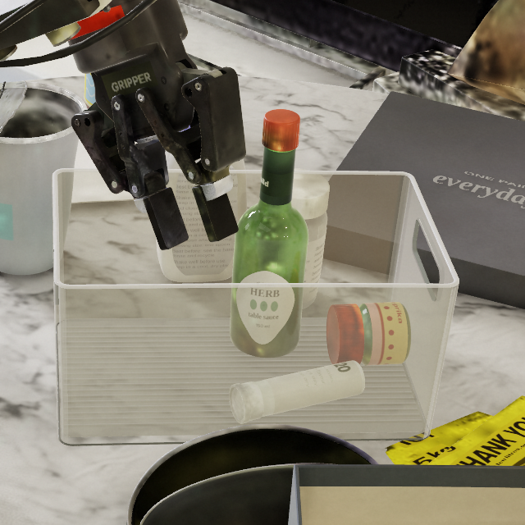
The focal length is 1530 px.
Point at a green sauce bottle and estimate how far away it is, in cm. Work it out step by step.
Position in the image: (261, 254)
Endpoints: (243, 214), (304, 218)
Apparent size = sqrt((304 - 243)^2 + (218 - 214)^2) = 61 px
Real size: about 4.2 cm
Depth = focal length * real size / apparent size = 1530 * 4.2 / 61 = 105.3 cm
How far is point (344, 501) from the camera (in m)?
0.816
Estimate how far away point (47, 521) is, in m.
0.925
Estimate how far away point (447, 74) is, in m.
1.704
